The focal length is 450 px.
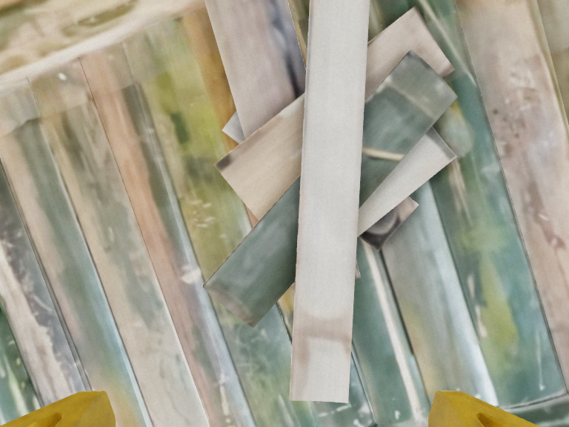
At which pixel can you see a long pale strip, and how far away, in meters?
(344, 40), 0.301 meters

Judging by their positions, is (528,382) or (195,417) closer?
(528,382)

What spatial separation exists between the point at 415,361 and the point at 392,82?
0.713 feet

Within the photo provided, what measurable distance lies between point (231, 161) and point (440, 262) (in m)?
0.177

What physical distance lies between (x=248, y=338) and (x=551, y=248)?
244 mm

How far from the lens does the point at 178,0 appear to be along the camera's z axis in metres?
0.340

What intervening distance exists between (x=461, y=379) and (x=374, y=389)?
0.070 meters

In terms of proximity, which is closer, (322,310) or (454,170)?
(322,310)

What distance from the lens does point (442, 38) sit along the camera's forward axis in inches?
12.91

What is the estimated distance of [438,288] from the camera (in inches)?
13.81

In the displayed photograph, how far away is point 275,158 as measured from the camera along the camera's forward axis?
315 mm

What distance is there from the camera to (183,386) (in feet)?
1.274

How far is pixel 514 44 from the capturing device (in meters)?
0.321

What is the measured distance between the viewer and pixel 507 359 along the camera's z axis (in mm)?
350

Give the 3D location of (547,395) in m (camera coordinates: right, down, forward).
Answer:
(0.204, 0.141, 0.350)

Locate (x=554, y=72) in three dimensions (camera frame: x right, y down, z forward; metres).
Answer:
(0.193, -0.101, 0.323)

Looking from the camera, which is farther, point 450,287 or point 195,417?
point 195,417

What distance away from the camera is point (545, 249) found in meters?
0.336
